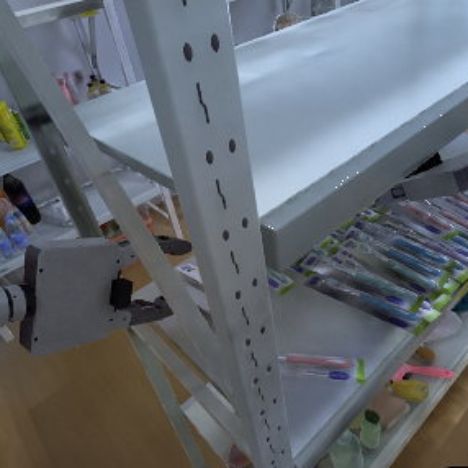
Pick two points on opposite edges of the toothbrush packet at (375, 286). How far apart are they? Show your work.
Actual span: about 24.2 cm
Opposite edges: (304, 258), (420, 305)
Span in pixels = sqrt((420 - 304)^2 + (305 - 258)^2) = 125 px
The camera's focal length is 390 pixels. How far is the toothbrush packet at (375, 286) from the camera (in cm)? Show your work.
Distance from the camera = focal length * actual span / span in pixels = 390 * 24.2 / 125 = 75.5 cm
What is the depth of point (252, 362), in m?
0.363
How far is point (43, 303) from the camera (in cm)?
51.9
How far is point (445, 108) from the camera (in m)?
0.420
